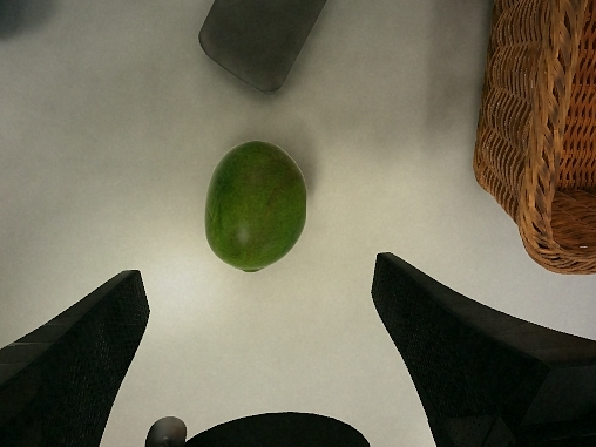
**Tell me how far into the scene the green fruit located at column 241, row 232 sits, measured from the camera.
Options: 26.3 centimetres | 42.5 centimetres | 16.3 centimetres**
16.3 centimetres

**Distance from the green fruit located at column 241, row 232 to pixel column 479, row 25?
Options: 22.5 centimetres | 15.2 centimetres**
22.5 centimetres

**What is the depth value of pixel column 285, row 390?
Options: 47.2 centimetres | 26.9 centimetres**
26.9 centimetres

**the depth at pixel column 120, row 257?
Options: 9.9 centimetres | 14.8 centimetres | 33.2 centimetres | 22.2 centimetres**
22.2 centimetres

